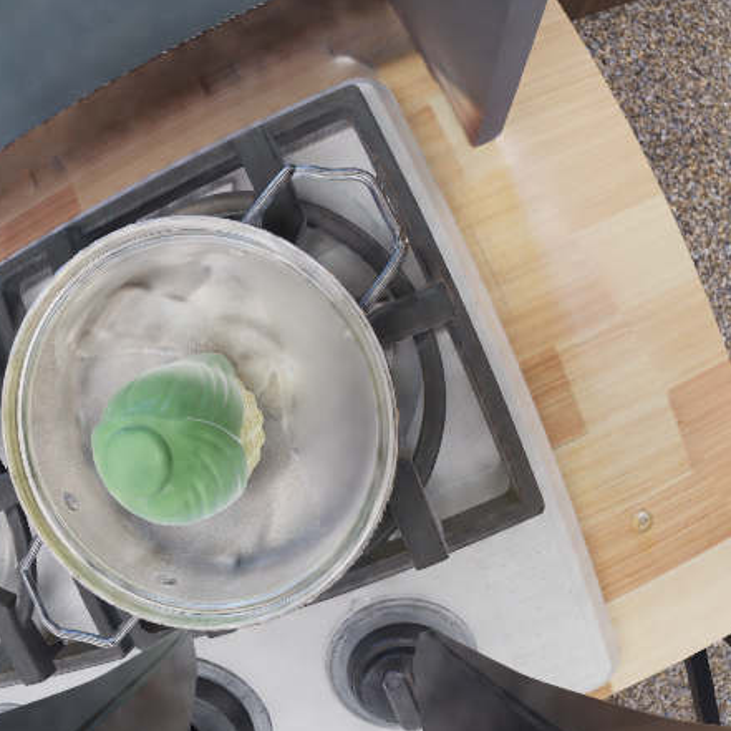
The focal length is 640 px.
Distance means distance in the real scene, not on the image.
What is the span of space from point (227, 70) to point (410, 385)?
12.2 cm

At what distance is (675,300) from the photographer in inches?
7.67

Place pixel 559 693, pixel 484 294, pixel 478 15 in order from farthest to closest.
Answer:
1. pixel 484 294
2. pixel 478 15
3. pixel 559 693

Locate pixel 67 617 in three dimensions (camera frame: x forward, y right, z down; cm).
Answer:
(19.6, -10.3, 9.0)

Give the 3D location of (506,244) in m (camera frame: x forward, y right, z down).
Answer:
(0.196, 0.045, -0.038)

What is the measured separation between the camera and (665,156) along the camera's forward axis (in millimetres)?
705

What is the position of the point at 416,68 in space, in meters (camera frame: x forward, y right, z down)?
(0.195, 0.019, -0.097)

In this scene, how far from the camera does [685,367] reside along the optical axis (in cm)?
19.5

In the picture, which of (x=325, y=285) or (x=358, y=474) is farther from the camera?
(x=358, y=474)

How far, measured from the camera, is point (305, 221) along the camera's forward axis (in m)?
0.17

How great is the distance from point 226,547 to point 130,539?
0.03 m

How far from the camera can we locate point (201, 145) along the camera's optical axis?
0.653 feet

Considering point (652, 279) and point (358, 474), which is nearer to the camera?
point (358, 474)

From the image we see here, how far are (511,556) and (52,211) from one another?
19.3cm

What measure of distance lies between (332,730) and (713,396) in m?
0.17

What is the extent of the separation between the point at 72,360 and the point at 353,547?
0.09m

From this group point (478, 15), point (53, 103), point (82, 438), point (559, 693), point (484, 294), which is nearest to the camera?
point (559, 693)

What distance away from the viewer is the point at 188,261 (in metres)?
0.16

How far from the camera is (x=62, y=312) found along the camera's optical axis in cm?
14.6

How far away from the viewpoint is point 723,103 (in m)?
0.70

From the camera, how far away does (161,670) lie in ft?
0.26

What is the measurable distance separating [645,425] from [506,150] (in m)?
0.10

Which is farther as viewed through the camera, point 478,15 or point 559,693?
point 478,15
